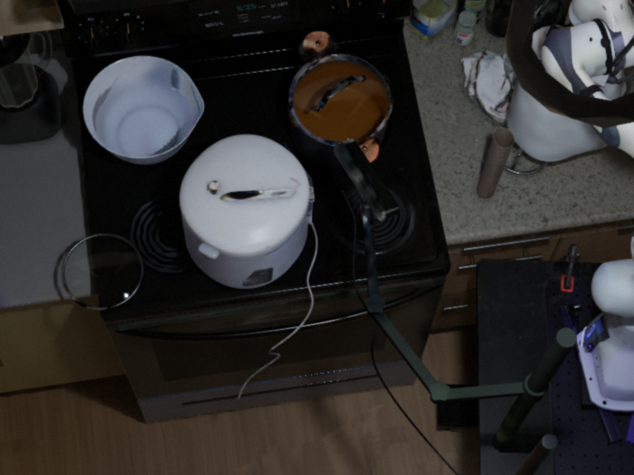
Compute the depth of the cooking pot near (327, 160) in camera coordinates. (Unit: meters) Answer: The camera is 2.95 metres from the cooking pot near (327, 160).
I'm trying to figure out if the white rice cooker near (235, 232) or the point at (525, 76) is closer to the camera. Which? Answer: The point at (525, 76), it seems.
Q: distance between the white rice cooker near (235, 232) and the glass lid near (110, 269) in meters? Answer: Around 0.36 metres, point to point.
